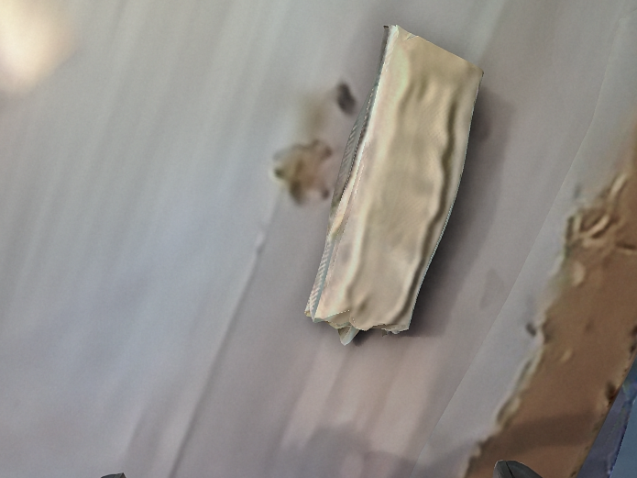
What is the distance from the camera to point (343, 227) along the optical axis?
0.130 m

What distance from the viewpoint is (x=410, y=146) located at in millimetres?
128

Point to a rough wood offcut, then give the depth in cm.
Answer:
(395,253), 13.1 cm

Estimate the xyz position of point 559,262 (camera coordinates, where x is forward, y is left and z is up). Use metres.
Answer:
(0.147, -0.051, -0.005)

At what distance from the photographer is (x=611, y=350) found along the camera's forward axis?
0.153 meters

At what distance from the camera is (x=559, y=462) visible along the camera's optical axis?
0.158 meters

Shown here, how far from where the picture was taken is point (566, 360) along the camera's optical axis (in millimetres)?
152

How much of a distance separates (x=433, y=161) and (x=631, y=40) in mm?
50

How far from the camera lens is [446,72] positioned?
0.124 meters

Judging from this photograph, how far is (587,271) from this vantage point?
0.487ft

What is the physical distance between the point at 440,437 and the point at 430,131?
7.0cm

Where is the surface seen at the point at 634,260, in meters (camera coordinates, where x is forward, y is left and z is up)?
(0.149, -0.068, -0.004)

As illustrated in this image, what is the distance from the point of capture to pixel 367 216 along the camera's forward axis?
12.9 centimetres

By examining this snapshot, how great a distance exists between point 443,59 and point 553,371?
7.4cm

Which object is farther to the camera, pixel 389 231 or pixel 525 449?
pixel 525 449

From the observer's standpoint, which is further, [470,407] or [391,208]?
[470,407]

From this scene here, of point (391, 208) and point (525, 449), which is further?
point (525, 449)
